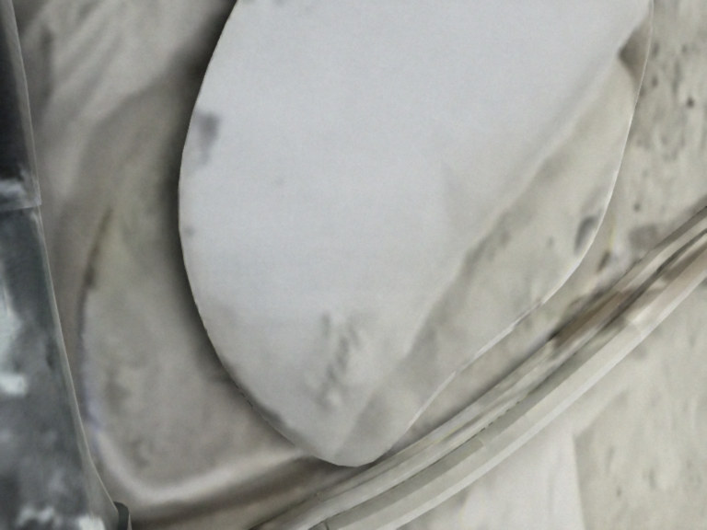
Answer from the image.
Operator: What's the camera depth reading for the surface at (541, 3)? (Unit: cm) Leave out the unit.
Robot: 20.3
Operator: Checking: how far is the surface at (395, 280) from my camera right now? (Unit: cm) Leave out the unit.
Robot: 20.8
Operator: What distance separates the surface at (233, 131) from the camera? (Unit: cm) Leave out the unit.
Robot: 18.7
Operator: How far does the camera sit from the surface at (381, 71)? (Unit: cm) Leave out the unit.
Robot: 19.4
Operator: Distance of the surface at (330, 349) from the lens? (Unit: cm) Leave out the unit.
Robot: 20.6
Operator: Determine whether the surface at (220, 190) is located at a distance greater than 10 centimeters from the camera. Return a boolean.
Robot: true
